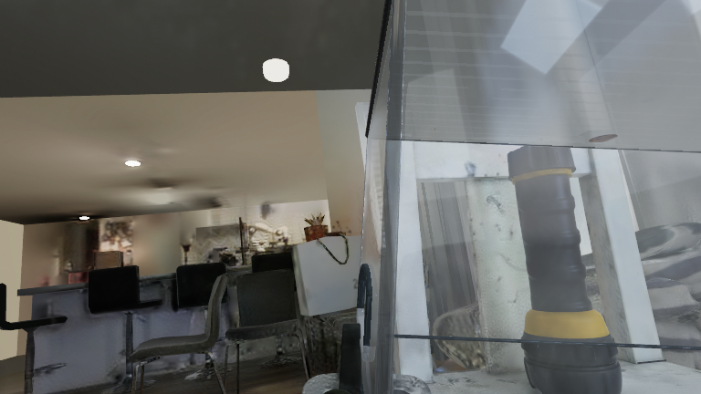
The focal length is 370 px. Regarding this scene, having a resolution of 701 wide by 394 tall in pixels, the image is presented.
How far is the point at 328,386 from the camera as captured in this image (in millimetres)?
117

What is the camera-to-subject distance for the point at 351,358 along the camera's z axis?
12.7 cm

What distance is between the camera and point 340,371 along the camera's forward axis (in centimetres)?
12.1

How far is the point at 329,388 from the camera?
0.116 meters

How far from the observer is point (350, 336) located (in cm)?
13.8

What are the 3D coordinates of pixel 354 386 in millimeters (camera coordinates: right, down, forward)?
(1, 59, 114)

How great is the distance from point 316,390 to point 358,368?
0.015m

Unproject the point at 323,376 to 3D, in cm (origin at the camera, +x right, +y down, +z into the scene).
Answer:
(-0.9, 5.9, 12.2)

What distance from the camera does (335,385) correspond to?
11.8 cm

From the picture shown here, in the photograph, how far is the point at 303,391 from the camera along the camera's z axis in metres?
0.115

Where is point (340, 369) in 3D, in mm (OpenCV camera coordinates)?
(-3, 57, 122)

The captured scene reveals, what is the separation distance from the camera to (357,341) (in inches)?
5.33

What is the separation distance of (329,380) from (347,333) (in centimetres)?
2.3

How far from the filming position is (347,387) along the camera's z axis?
0.374 feet
